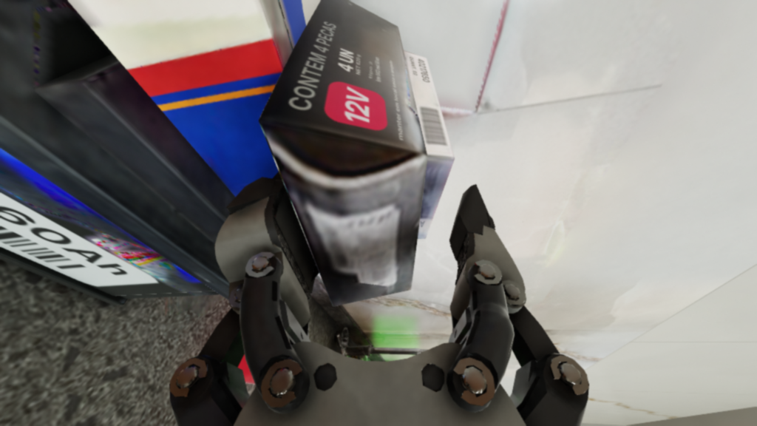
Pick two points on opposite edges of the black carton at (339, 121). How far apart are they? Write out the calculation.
Actual size ≈ 14.8 cm
Endpoints: (314, 11), (379, 296)
Size in pixels = √((379 − 314)² + (296 − 11)²) = 292 px
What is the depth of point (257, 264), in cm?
7.4
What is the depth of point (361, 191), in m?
0.09
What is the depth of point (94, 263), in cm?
18.0
